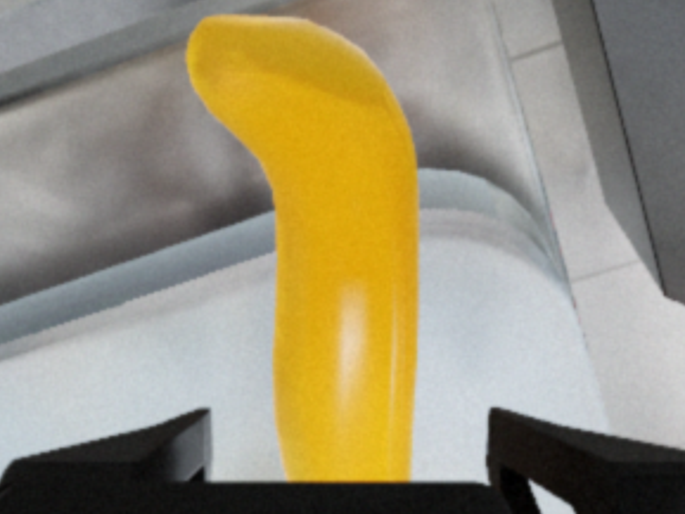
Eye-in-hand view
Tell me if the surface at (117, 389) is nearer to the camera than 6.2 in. Nope.
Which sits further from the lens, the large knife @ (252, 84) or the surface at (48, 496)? That's the large knife @ (252, 84).
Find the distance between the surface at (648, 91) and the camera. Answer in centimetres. It's roughly 85.5 cm from the lens.
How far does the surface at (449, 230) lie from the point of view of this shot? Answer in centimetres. Roughly 21.1 cm.
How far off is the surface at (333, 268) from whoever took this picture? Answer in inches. About 7.3 in.
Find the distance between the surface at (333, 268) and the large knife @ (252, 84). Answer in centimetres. My estimate is 3.9 cm.
